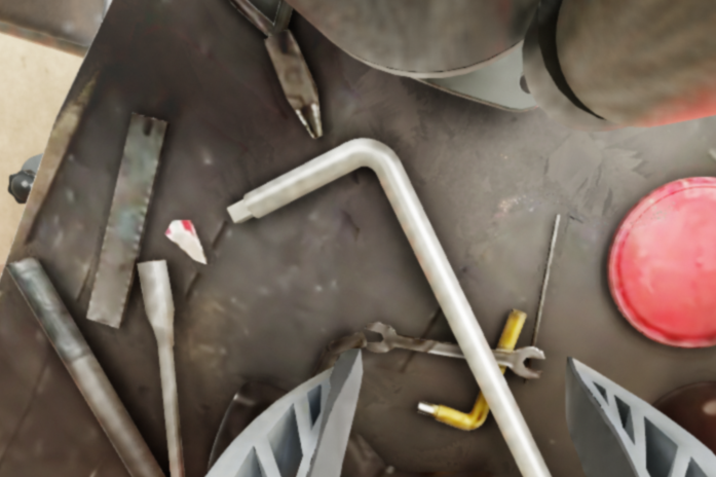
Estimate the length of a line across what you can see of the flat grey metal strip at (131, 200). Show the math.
Physical size ≈ 14.4 cm
Edges: (102, 323), (151, 117)
Size in the image = sqrt((151 - 102)^2 + (323 - 117)^2) = 212 px
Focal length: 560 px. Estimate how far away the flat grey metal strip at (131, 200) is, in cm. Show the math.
Distance from the camera = focal length * physical size / size in the image = 560 * 14.4 / 212 = 38.0 cm
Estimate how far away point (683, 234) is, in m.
0.351
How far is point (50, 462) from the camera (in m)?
0.412
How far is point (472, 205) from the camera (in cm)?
36.0
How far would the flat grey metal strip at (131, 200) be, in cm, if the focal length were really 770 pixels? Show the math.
Distance from the camera = focal length * physical size / size in the image = 770 * 14.4 / 212 = 52.3 cm
